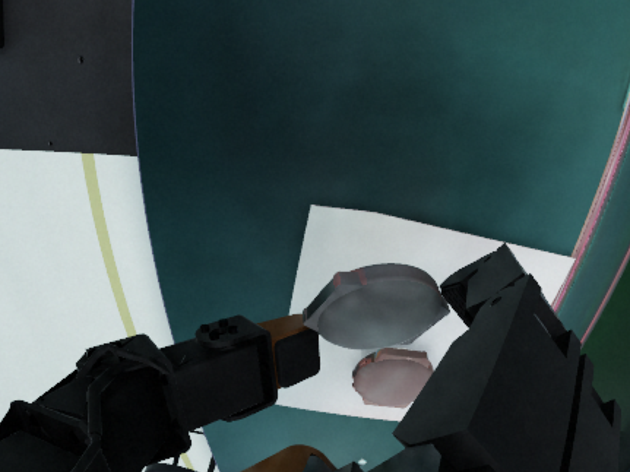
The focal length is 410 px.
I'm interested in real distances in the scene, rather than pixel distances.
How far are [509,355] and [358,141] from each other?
5.38 inches

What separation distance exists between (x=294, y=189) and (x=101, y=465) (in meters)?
0.149

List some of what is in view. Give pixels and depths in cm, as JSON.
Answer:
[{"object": "watch", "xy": [372, 298], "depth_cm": 15.1}]

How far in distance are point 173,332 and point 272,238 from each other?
112 millimetres

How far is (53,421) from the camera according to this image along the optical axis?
97mm

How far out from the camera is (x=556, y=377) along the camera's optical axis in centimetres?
7.3

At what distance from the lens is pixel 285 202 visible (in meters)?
0.208

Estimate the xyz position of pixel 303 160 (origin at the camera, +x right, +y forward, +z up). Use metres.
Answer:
(-0.006, 0.194, 0.036)

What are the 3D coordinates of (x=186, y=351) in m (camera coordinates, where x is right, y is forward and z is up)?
(-0.050, 0.148, -0.043)

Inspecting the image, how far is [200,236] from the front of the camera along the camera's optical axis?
0.737 ft

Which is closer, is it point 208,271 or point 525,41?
point 525,41

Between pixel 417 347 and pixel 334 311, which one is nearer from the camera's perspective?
pixel 334 311

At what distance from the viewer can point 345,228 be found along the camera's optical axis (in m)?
0.209

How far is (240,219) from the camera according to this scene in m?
0.216

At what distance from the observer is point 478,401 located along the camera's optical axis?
57 mm

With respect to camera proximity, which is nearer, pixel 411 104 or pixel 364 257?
pixel 411 104

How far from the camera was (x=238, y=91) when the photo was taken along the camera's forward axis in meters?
0.180

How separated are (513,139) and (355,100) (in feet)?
0.254
